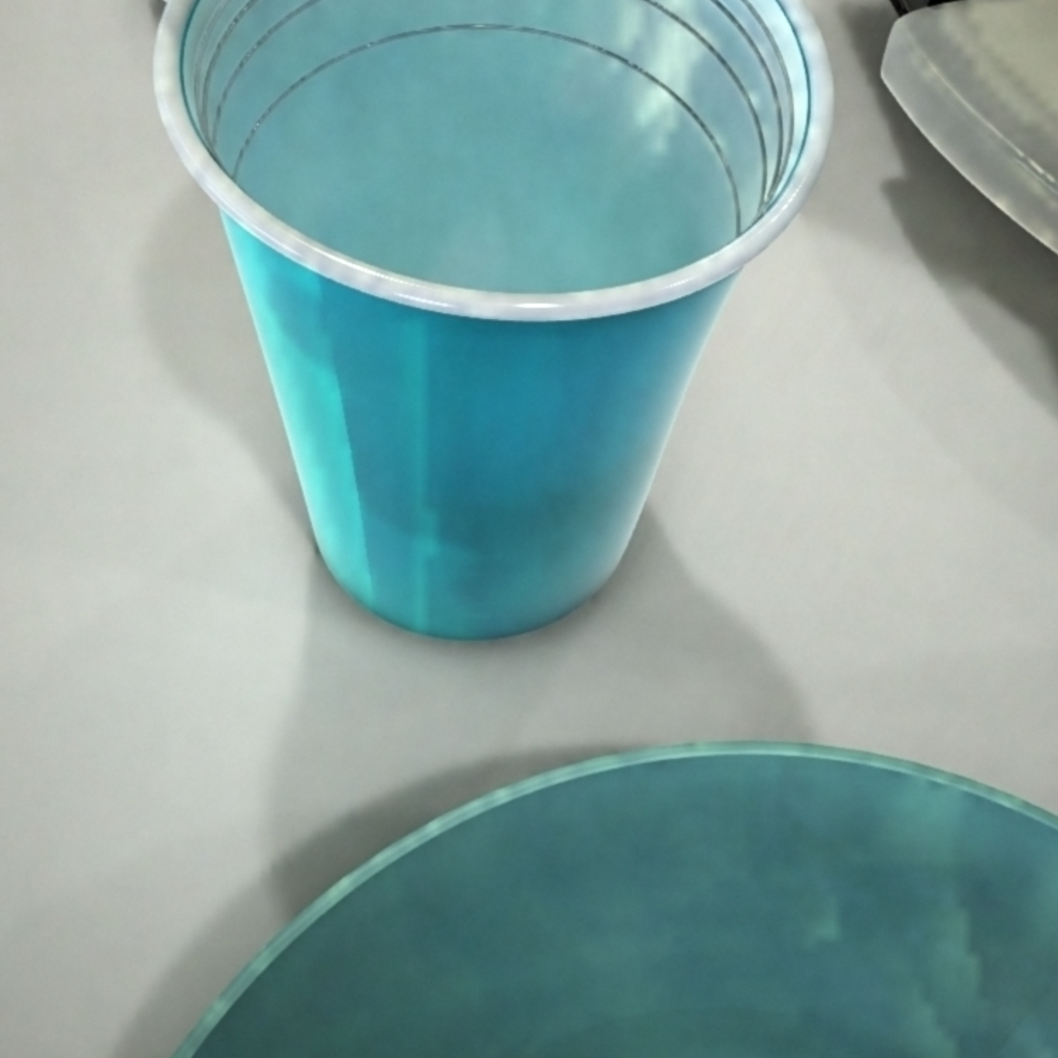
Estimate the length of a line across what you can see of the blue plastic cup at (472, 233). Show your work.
Real size ~ 8.9 cm
Edge pixels: (251, 315), (834, 101)
Size in pixels = sqrt((834 - 251)**2 + (315 - 101)**2) = 621 px
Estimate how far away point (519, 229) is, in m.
0.308
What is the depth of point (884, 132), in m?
0.402
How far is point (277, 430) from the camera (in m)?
0.326
